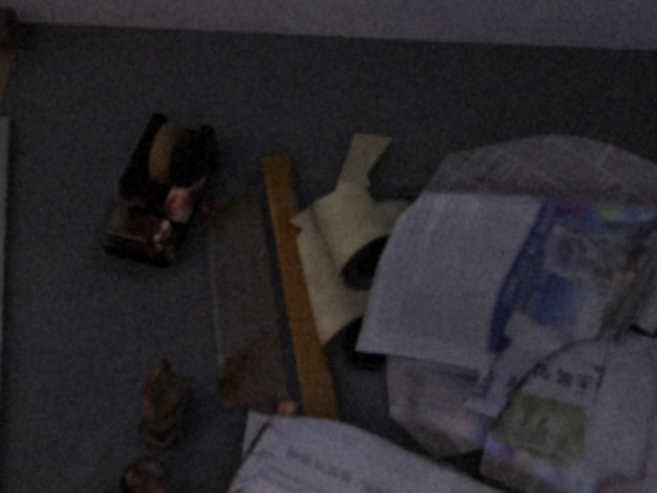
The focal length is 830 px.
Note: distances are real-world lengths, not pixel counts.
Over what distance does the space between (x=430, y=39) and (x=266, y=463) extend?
1.762 ft

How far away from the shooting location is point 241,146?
2.845 ft

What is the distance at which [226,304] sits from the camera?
30.32 inches

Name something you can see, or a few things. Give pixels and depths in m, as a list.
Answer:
- flat metal blade (245, 383): 0.732 m
- wooden yardstick (306, 344): 0.744 m

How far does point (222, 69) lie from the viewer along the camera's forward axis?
0.920 m

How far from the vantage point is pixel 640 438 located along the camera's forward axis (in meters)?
0.681

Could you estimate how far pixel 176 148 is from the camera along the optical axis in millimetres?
791

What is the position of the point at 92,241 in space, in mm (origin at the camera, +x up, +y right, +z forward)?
(5, -218, 803)

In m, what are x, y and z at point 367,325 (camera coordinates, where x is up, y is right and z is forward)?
(-0.070, 0.035, 0.737)

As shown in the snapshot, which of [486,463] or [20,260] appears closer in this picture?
[486,463]

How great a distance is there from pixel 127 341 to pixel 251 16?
0.393 meters

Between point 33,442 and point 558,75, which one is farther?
point 558,75

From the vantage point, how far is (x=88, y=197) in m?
0.828

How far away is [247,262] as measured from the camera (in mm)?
793

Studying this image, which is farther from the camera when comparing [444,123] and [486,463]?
[444,123]

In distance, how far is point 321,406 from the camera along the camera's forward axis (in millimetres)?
716

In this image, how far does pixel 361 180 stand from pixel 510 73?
244 millimetres

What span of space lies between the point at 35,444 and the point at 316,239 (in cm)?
29.2
